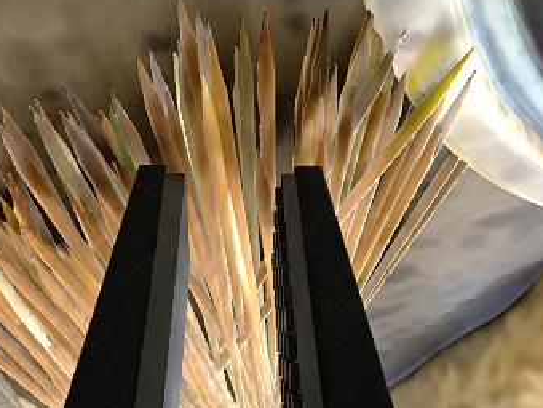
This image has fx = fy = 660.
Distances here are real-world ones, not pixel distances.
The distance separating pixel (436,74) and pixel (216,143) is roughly 4 centimeters.
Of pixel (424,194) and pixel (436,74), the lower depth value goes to pixel (436,74).
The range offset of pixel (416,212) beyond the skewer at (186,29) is 8 centimeters.
